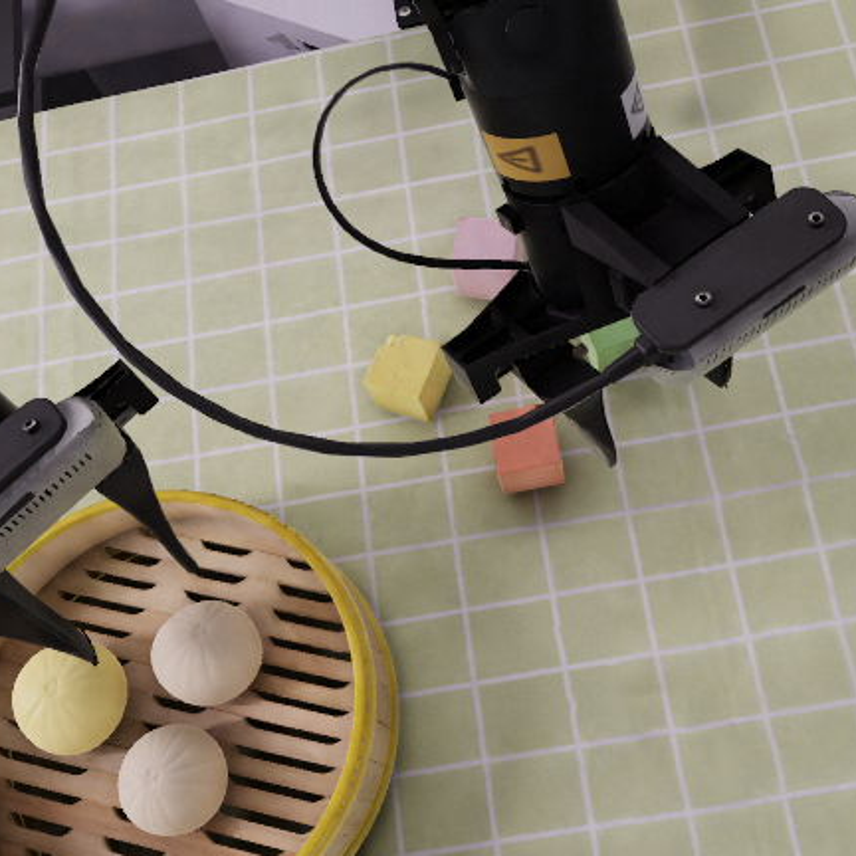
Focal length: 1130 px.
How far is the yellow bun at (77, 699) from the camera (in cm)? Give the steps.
True span ≈ 5.2 cm
Endpoints: (14, 707), (126, 693)
Span in the image = √((126 − 14)² + (707 − 693)²) = 113 px
Depth = focal length × true span ÷ span in the image = 1130 × 5.2 ÷ 113 = 52.0 cm
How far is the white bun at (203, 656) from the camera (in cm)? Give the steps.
True span ≈ 5.2 cm
Endpoints: (168, 692), (246, 614)
Span in the image = √((246 − 168)² + (692 − 614)²) = 110 px
Depth = focal length × true span ÷ span in the image = 1130 × 5.2 ÷ 110 = 53.4 cm
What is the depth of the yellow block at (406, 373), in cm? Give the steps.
True span ≈ 4.7 cm
Endpoints: (372, 359), (445, 390)
Span in the image = √((445 − 372)² + (390 − 359)²) = 79 px
Depth = focal length × true span ÷ span in the image = 1130 × 4.7 ÷ 79 = 67.2 cm
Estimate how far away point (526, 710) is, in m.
0.577
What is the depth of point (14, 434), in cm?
39.5
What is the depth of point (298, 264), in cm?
69.2
